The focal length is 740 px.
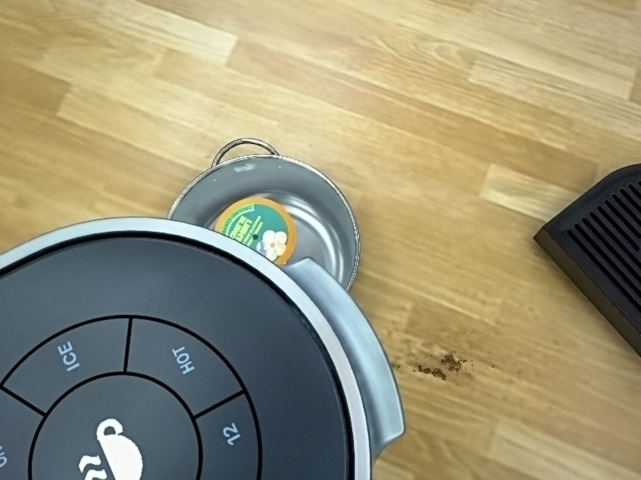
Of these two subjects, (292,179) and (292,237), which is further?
(292,179)

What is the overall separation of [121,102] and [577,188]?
33.0 cm

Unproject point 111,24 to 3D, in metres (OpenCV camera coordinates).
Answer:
(-0.157, -0.162, 0.561)

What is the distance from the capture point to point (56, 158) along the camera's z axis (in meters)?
0.53

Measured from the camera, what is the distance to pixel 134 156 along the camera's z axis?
1.736 feet

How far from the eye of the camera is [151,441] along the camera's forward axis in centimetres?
17.2

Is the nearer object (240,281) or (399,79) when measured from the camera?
(240,281)

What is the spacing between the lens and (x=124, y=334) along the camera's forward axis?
0.18m

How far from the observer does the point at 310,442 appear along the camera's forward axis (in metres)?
0.17

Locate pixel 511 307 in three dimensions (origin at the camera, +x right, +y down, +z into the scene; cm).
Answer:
(12.5, 4.5, 49.0)

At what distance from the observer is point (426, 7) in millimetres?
557

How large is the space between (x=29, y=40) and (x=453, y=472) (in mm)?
432

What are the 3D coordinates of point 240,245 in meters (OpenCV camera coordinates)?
(-0.020, 0.001, 0.186)

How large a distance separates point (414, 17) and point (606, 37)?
14.1 cm

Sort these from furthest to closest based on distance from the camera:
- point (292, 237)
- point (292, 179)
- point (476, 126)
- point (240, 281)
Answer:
point (476, 126)
point (292, 179)
point (292, 237)
point (240, 281)

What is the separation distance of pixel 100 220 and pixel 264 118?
355 millimetres

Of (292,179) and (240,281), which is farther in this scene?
(292,179)

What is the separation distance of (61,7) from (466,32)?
12.07 inches

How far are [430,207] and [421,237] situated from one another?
0.02 m

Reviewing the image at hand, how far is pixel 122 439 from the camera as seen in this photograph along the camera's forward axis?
6.78 inches

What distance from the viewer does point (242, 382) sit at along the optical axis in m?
0.17

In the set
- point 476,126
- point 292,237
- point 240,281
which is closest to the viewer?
point 240,281

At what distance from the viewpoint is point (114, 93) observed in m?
0.54
